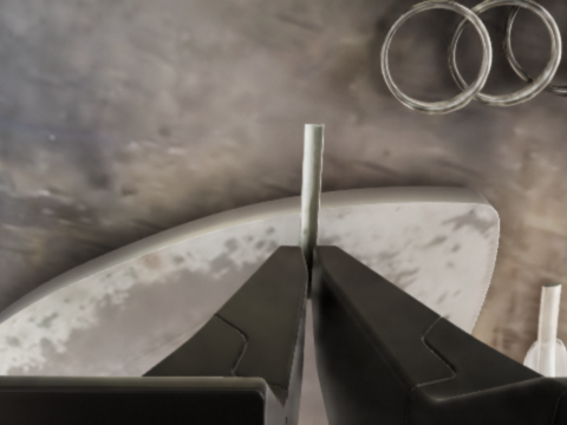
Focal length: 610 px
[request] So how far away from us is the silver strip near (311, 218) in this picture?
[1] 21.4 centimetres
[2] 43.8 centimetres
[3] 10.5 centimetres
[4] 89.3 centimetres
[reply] [3]
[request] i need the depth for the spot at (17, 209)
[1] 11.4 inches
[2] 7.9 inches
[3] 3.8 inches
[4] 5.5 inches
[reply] [4]
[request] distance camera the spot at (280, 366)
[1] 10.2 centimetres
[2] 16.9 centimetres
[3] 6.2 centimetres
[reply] [3]
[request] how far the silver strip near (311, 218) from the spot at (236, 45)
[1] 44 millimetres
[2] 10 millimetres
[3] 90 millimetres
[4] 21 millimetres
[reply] [1]
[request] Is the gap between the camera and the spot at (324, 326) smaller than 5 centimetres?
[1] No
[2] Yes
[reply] [1]
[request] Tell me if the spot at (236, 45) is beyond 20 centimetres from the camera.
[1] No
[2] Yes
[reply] [1]
